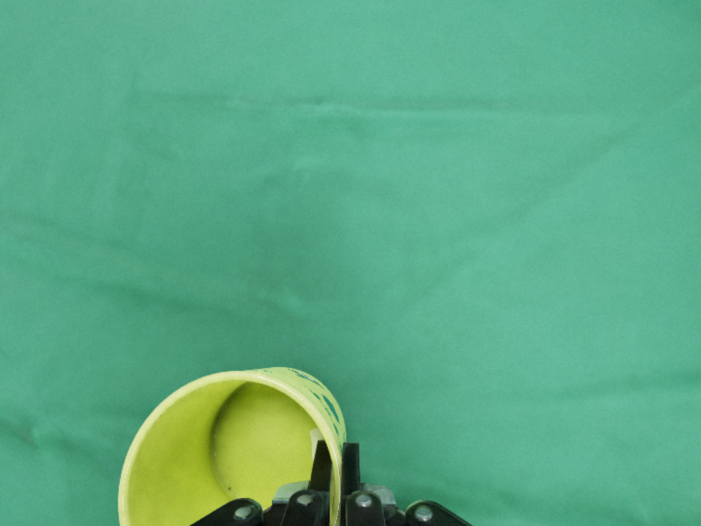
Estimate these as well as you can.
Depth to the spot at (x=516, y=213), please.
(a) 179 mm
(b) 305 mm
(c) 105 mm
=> (b)
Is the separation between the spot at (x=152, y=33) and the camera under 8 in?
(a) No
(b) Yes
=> (a)
